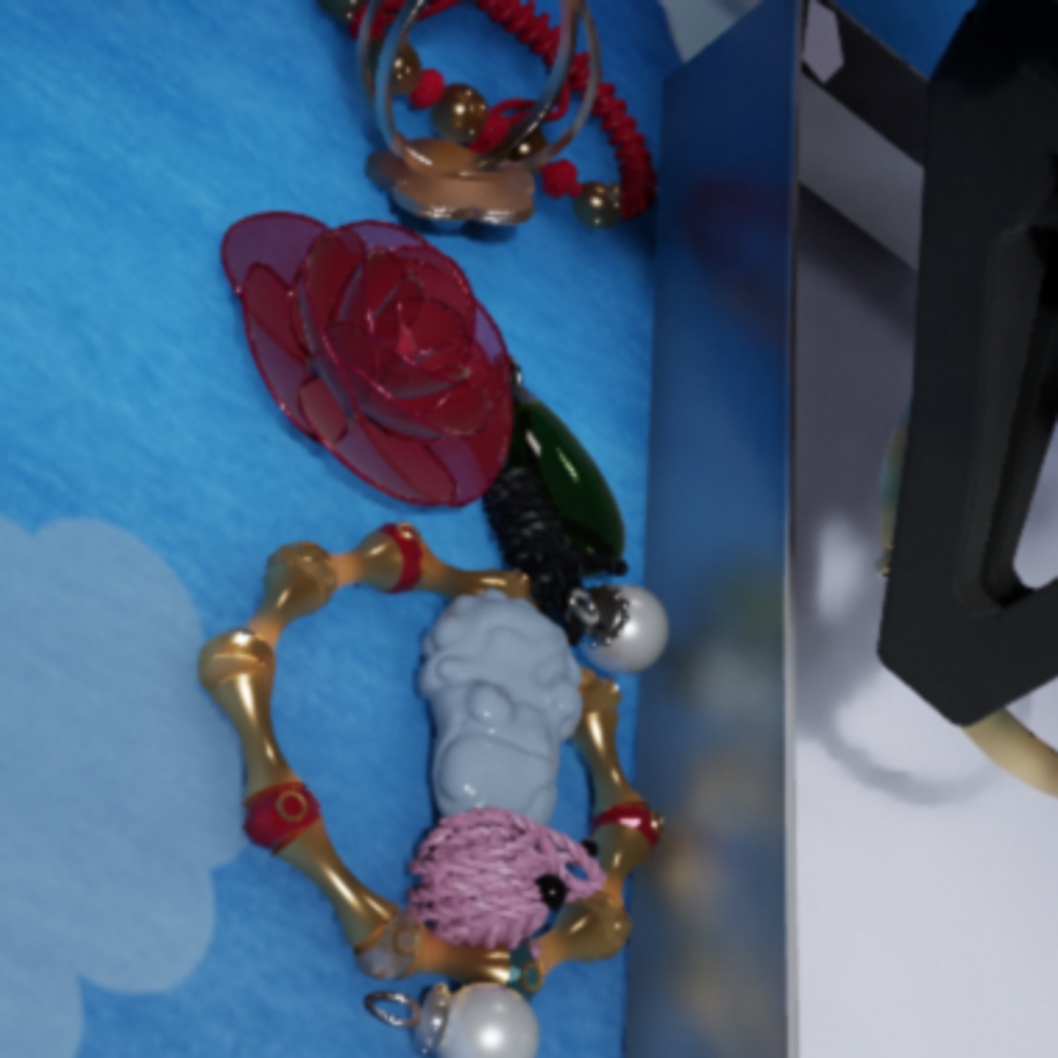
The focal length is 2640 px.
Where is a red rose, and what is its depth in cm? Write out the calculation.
Pixel: (346, 335)
Edges: (293, 211), (471, 503)
Size in pixels = sqrt((471 - 293)**2 + (503 - 211)**2) = 342 px
Physical size ~ 5.0 cm
Distance = focal length * physical size / size in pixels = 2640 * 5.0 / 342 = 38.6 cm
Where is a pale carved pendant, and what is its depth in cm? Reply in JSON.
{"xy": [485, 778], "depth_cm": 34.6}
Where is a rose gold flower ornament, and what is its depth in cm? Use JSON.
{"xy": [452, 196], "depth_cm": 40.1}
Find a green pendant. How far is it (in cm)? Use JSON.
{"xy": [541, 494], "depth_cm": 38.4}
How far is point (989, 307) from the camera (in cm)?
28.7
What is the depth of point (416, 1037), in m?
0.330
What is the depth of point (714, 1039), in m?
0.340
